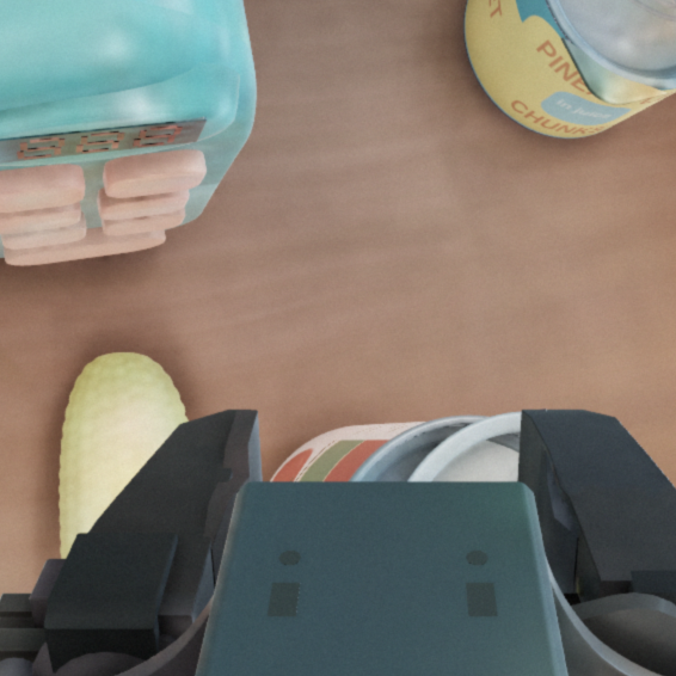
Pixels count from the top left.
On which side, left or right, of the fingers is point x=613, y=215?
right
If the hand keeps moving straight where it points, how far until the fingertips are level with point x=425, y=44? Round it.
approximately 0.18 m
Teleop check: in the wrist view, should I jog up or down to line up with point x=425, y=44, and how far? Round it.
0.03 m up
Is point x=245, y=80 located on the left relative to the gripper in this image? (yes/no)
yes
How far forward must the end effector still travel before its fingertips come level with point x=613, y=215? Round it.
approximately 0.17 m
